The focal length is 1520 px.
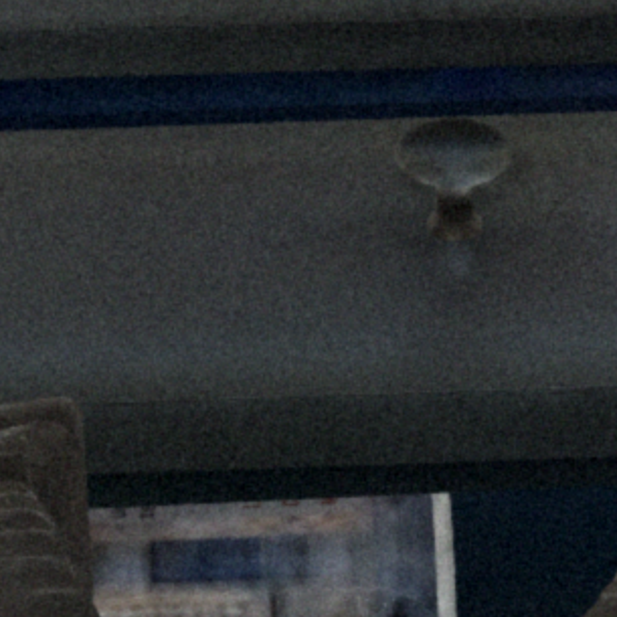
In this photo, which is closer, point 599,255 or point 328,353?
point 328,353

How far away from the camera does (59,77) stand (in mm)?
536

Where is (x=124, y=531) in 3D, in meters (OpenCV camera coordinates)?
(-0.049, 0.059, 0.418)

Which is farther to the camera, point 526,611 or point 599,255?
point 526,611

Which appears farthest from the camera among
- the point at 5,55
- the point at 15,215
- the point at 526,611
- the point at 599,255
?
the point at 5,55

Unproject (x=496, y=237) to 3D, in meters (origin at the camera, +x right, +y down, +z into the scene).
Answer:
(0.047, -0.018, 0.377)

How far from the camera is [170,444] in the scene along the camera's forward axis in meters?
0.328

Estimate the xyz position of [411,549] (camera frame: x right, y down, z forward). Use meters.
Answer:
(0.028, 0.064, 0.412)

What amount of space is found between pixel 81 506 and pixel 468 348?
0.585 feet

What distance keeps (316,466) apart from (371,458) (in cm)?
1.2

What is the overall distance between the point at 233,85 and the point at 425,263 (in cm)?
20.3

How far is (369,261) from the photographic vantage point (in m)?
0.370

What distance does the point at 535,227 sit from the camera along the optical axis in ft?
1.250

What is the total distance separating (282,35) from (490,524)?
18.2 centimetres

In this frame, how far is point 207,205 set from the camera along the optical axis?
0.402m

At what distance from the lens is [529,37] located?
0.522m

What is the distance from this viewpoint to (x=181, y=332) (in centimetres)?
34.6

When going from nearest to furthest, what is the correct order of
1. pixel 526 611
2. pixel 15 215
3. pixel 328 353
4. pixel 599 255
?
pixel 328 353 < pixel 599 255 < pixel 15 215 < pixel 526 611

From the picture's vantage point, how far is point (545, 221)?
0.384 m

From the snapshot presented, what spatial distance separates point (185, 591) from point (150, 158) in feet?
0.388

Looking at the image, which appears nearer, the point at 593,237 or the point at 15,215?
the point at 593,237

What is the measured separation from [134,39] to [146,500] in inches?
8.81

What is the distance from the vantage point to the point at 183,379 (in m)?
0.329
